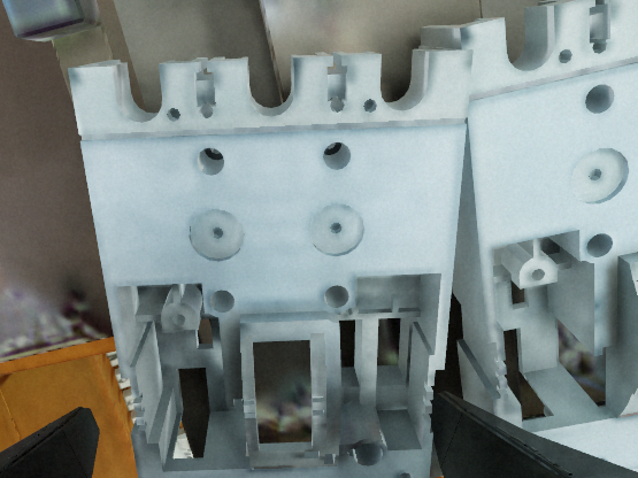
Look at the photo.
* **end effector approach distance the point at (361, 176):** 1.2 cm
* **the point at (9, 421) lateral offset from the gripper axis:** 16.3 cm left
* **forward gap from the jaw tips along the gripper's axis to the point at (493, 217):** 0.9 cm
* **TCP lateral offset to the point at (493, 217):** 4.9 cm right
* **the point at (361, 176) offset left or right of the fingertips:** 2.1 cm right
